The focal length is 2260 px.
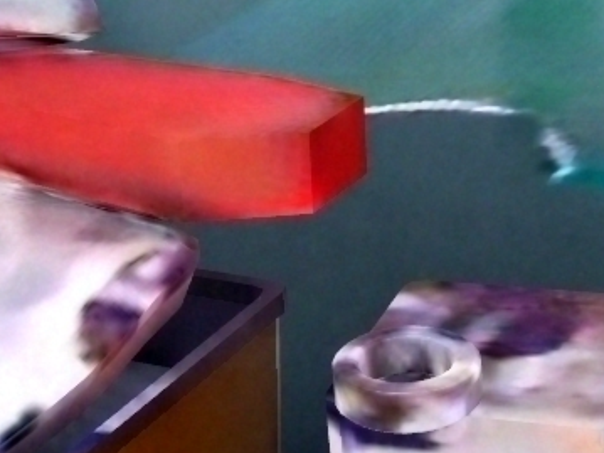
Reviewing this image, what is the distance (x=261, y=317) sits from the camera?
2.056 feet

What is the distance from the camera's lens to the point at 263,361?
2.086 ft

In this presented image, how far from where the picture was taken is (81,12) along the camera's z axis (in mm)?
680

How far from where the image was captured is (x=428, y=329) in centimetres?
64.3

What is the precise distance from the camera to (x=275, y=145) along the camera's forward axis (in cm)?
58.9

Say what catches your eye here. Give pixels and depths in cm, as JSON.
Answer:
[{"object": "red rectangular block", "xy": [71, 101], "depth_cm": 62.8}]
